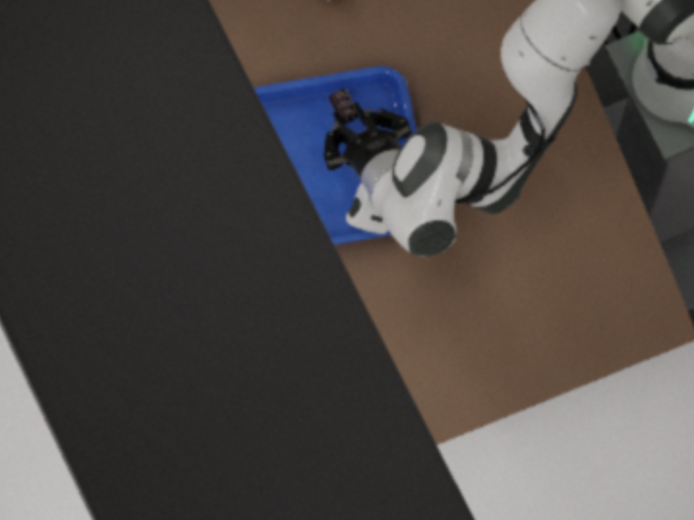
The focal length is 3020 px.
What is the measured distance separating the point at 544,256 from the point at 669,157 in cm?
31.8

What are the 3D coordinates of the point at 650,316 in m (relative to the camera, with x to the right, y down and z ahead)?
(0.449, 0.083, 4.471)

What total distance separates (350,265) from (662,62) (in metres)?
0.57

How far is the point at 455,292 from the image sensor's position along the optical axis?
14.685 feet

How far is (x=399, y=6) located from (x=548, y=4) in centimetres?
60.3

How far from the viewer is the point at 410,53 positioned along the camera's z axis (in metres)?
4.59

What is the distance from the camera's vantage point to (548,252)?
177.11 inches

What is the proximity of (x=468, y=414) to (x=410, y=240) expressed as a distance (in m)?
0.34

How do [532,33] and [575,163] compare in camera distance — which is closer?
[532,33]

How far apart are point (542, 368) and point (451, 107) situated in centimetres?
42.9

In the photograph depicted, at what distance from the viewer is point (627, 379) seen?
4443 mm

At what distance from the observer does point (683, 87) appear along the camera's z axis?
4590 millimetres

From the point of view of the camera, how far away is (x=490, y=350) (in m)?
4.45

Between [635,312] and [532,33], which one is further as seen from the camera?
[635,312]

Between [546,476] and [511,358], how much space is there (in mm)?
184

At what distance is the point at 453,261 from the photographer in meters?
4.49

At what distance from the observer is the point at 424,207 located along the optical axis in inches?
165.51

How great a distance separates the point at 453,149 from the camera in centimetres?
420.0

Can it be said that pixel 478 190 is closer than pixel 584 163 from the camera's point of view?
Yes

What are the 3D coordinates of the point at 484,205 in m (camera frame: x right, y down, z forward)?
(0.194, -0.076, 4.271)

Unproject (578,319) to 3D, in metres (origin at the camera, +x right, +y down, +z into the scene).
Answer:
(0.343, 0.089, 4.467)
